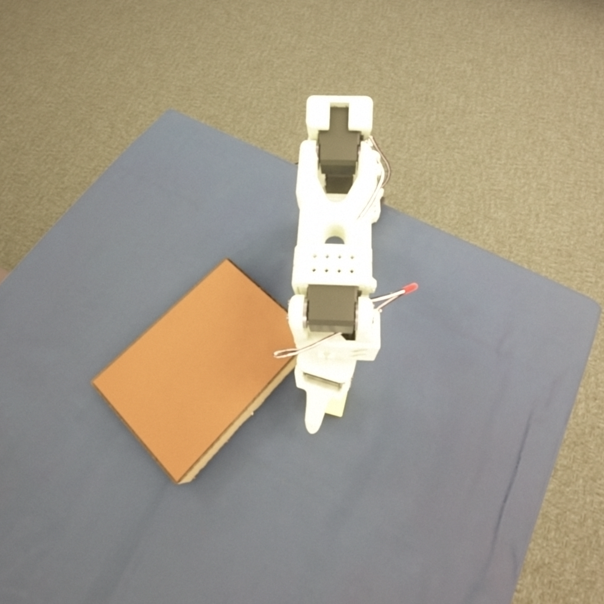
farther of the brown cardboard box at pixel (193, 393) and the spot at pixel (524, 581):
spot at pixel (524, 581)
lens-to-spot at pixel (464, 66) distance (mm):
1564
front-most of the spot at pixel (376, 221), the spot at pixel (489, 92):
spot at pixel (376, 221)
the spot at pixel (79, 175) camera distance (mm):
1548
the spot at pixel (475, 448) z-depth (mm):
377
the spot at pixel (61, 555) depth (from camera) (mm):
393
